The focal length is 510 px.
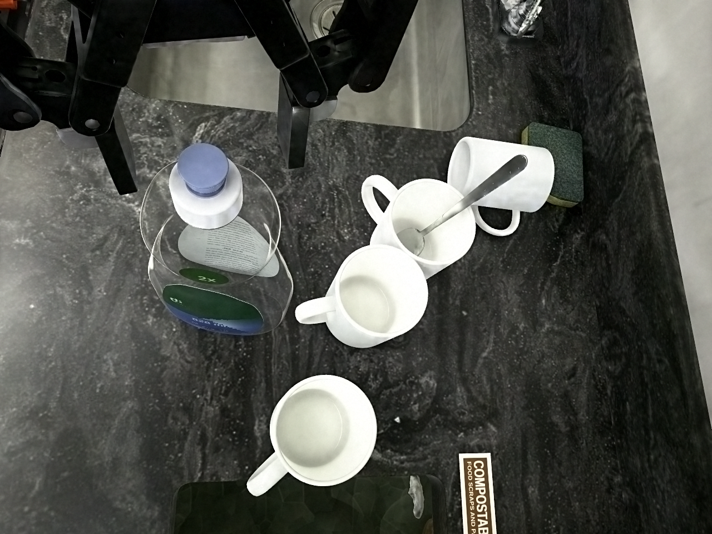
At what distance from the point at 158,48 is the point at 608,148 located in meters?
0.571

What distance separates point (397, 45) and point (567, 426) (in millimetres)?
451

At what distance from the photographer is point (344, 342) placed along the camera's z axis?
46.7 centimetres

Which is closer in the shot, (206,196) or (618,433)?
(206,196)

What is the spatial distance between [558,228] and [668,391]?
200mm

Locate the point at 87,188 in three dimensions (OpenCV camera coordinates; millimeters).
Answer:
(-250, -73, 472)

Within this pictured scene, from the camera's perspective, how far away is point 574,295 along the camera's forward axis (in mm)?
549

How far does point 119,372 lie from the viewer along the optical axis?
1.423 feet

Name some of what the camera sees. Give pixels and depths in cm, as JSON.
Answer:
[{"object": "metal spoon", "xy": [411, 242], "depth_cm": 49.1}, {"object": "clear bottle", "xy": [203, 281], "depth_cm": 26.9}, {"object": "white mug", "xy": [381, 282], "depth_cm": 49.1}]

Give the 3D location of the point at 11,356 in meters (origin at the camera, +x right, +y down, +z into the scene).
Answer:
(-0.285, 0.074, 0.420)

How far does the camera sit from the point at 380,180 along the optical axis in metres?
0.452

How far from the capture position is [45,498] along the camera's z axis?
397 mm

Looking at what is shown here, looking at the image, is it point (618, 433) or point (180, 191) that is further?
point (618, 433)

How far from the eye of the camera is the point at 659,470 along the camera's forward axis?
0.454 metres

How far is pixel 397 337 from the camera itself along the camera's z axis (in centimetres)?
49.4

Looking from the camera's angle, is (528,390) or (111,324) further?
(528,390)

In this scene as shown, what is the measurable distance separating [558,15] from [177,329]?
59.7cm

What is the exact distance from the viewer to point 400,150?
554 mm
